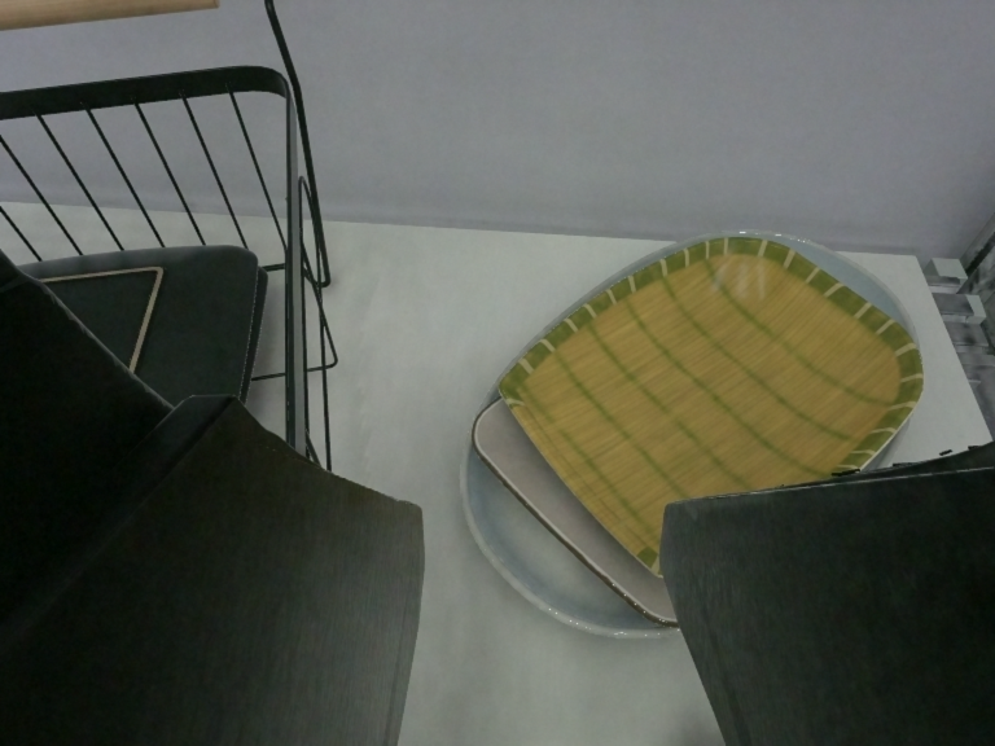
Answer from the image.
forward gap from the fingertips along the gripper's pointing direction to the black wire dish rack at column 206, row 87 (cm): 32.1
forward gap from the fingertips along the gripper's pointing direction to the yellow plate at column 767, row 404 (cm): 24.6
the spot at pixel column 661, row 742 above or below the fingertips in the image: below
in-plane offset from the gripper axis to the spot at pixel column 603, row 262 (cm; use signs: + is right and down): 7.3, 8.4
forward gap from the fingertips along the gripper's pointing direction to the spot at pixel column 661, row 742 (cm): 10.9
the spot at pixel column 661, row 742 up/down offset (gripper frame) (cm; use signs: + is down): 22.4
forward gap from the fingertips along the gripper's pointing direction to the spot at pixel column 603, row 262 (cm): 39.7
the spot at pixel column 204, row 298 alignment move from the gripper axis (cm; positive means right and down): -18.1, 7.0
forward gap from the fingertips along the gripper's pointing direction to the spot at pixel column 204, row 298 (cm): 28.0
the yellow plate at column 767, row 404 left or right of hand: right
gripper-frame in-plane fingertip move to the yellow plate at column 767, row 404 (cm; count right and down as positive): 14.9, 12.3
